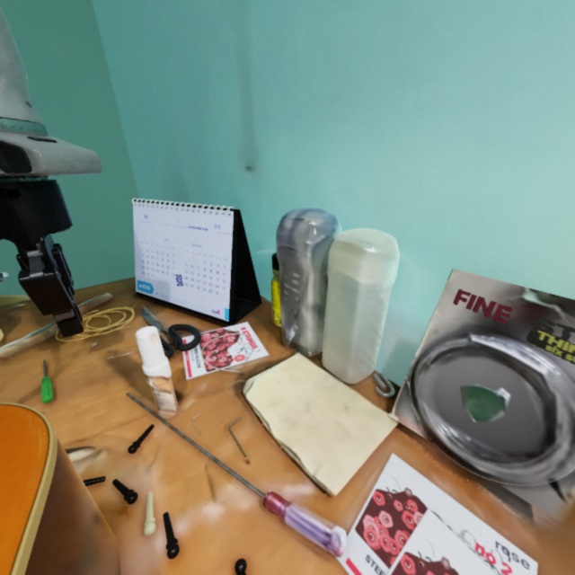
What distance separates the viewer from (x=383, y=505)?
194 millimetres

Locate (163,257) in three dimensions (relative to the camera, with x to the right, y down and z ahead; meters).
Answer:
(-0.225, -0.055, 0.469)

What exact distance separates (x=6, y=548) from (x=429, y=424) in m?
0.255

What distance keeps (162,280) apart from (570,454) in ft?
1.754

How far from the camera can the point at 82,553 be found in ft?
0.409

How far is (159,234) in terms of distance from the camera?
46.4cm

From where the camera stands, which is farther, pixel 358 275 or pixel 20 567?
pixel 358 275

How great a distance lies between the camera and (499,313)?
0.648 feet

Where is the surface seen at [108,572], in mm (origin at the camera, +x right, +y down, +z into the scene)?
(-102, 162, 147)

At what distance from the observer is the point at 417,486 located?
0.205 metres

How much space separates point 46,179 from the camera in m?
0.268

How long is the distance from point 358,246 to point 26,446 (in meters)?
0.252

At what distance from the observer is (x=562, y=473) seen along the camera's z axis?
16.4 cm

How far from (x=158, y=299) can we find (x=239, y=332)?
0.206 m

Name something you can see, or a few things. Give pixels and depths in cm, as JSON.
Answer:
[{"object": "beige cloth", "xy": [319, 437], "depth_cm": 23.6}, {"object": "screwdriver", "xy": [328, 532], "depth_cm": 17.0}, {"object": "desk calendar", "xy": [189, 276], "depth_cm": 44.6}, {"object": "black scissors", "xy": [170, 335], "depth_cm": 38.5}, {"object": "translucent bottle", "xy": [349, 264], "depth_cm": 24.7}]

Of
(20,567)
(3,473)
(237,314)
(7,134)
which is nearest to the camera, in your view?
(20,567)

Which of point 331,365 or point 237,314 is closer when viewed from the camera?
point 331,365

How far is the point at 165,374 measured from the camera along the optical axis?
0.245 m
